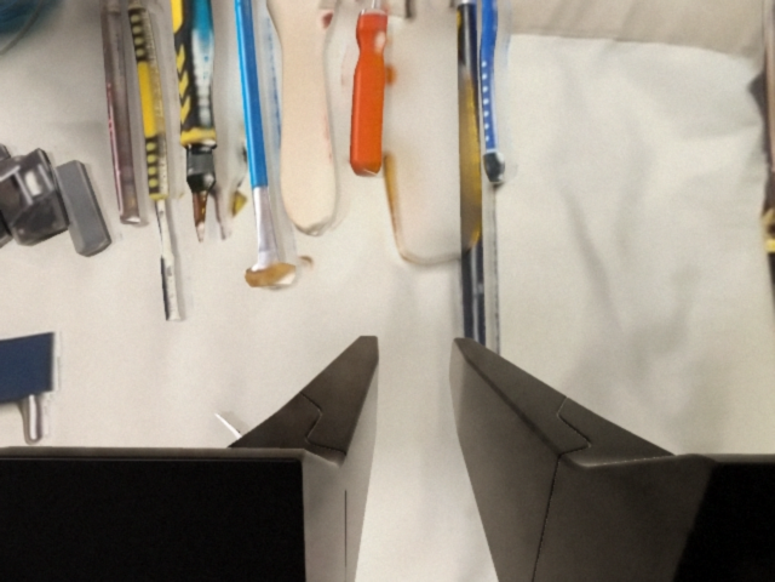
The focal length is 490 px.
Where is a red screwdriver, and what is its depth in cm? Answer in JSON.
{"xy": [374, 86], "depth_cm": 19.1}
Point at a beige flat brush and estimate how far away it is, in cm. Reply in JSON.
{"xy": [297, 172], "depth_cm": 19.1}
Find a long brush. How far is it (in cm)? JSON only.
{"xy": [474, 227], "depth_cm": 19.2}
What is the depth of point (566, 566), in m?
0.06
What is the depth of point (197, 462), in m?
0.04
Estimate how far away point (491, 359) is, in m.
0.10
